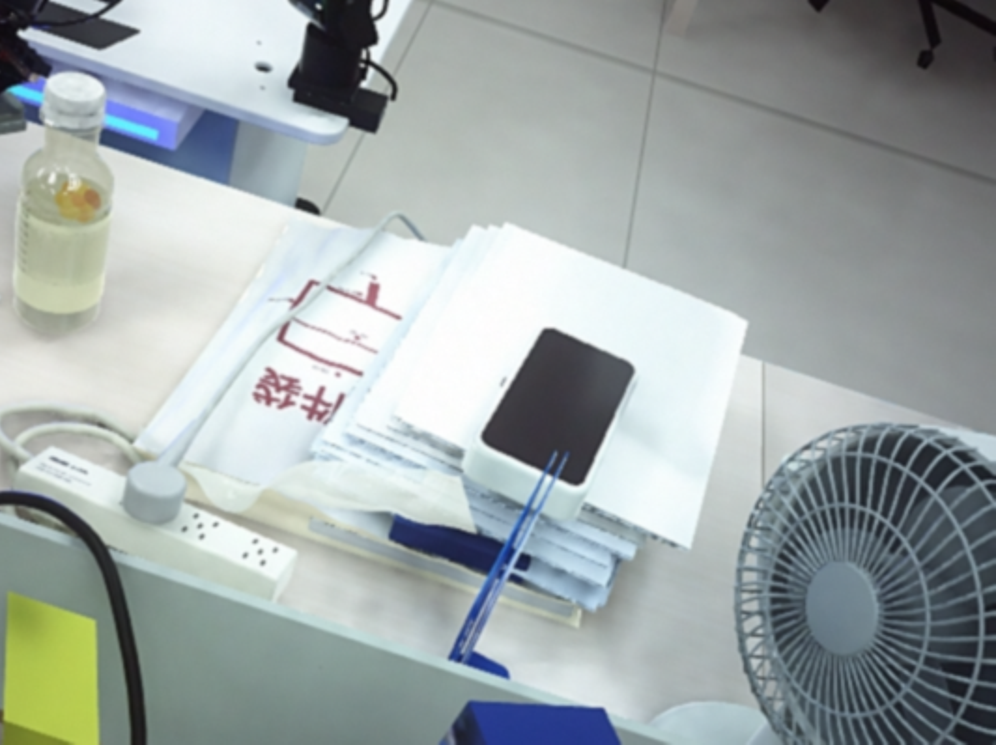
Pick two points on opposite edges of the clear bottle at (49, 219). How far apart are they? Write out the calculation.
Physical span ~ 6.7 cm
Edges: (16, 216), (111, 226)
Apparent span = sqrt((111 - 16)**2 + (226 - 216)**2) = 96 px
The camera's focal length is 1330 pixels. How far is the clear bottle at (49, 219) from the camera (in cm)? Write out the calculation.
Depth = focal length * physical span / apparent span = 1330 * 6.7 / 96 = 92.8 cm
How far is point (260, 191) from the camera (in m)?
1.82
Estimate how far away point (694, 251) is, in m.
2.79
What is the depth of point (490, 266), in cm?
108.1
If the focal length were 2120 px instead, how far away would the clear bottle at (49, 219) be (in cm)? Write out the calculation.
Depth = focal length * physical span / apparent span = 2120 * 6.7 / 96 = 148.0 cm
